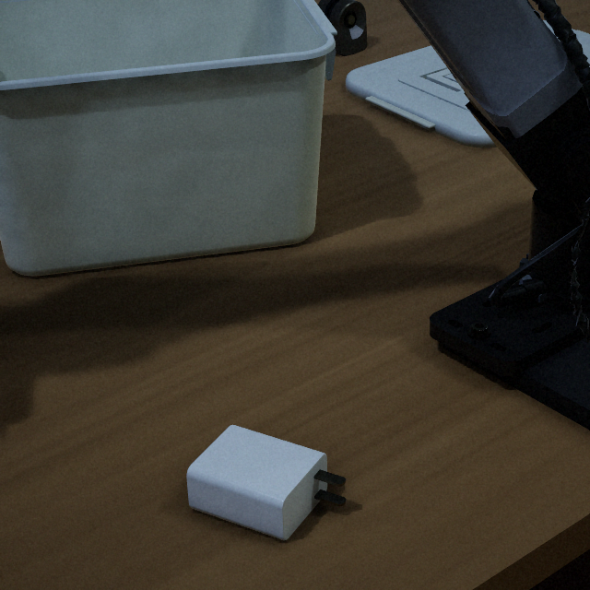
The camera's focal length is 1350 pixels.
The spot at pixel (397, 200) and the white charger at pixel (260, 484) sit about 0.38 metres from each other.
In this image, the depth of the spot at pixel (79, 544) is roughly 0.67 metres.
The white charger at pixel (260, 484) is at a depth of 0.67 metres.
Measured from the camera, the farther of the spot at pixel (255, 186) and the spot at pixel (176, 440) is the spot at pixel (255, 186).
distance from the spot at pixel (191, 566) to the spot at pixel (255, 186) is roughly 0.32 metres
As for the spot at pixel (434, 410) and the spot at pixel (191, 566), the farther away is the spot at pixel (434, 410).
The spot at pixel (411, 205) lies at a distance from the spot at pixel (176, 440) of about 0.32 metres.
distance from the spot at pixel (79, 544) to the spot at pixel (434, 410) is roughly 0.22 metres
